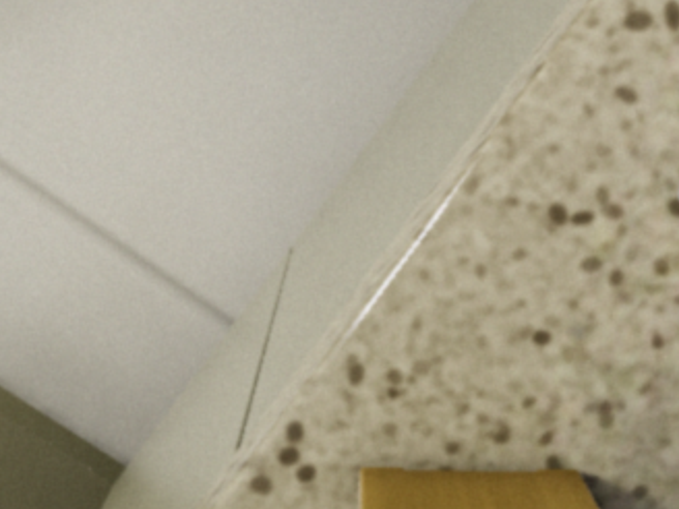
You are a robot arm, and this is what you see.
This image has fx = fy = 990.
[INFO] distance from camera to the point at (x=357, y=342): 37.1 centimetres
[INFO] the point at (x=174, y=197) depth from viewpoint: 120.0 centimetres
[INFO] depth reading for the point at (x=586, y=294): 36.7 centimetres
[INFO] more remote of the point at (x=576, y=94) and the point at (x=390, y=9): the point at (x=390, y=9)
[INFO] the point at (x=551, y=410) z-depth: 37.6 centimetres
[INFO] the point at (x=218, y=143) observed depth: 118.6 centimetres
